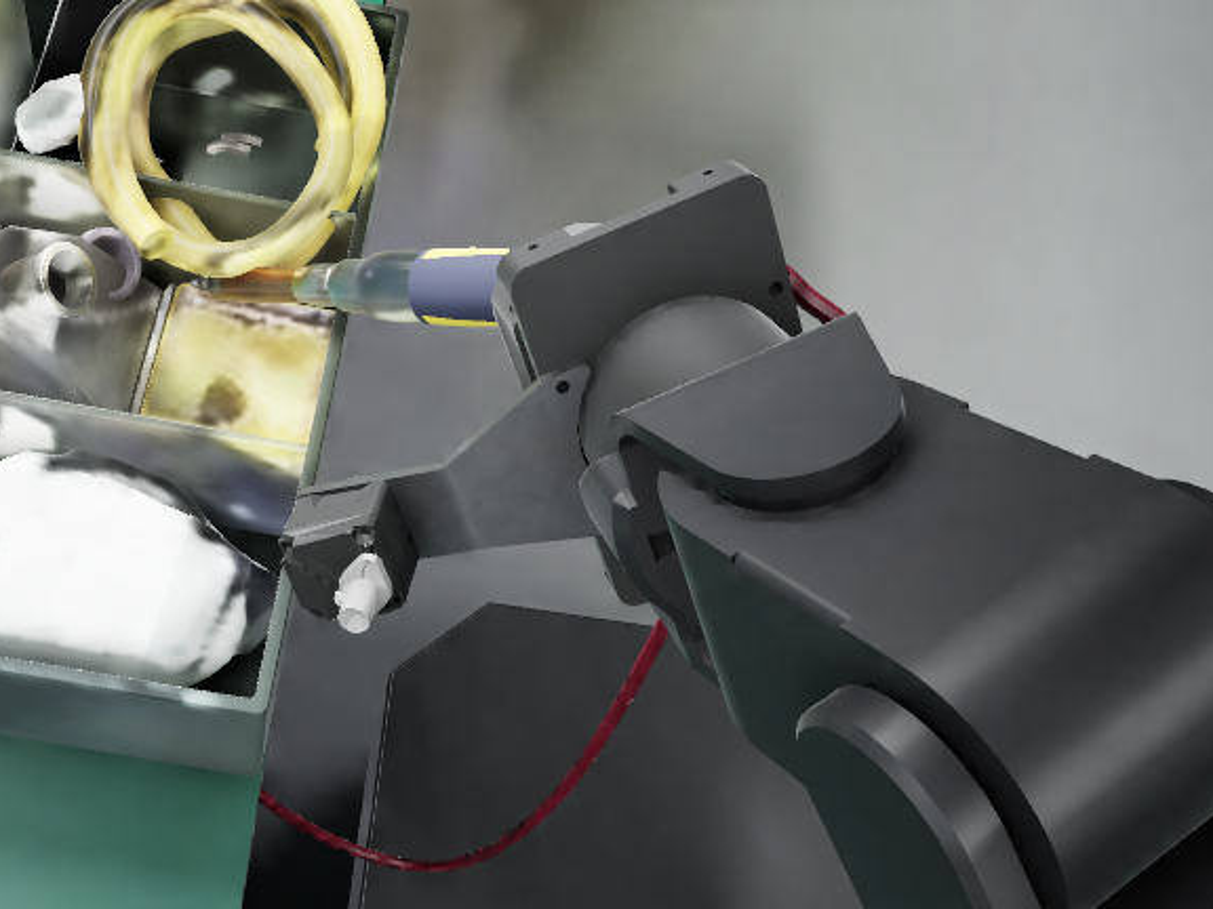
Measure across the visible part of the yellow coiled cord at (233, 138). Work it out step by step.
True size ≈ 10.6 cm
Edges: (77, 138), (379, 138)
Size in pixels = 379 − 77 = 302 px
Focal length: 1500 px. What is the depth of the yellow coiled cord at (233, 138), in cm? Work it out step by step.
Depth = focal length × true size ÷ size in pixels = 1500 × 10.6 ÷ 302 = 52.6 cm
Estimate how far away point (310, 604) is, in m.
0.365
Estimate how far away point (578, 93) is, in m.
1.629
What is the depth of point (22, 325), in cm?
49.7
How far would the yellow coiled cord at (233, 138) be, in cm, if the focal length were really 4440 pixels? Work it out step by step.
Depth = focal length × true size ÷ size in pixels = 4440 × 10.6 ÷ 302 = 155.8 cm
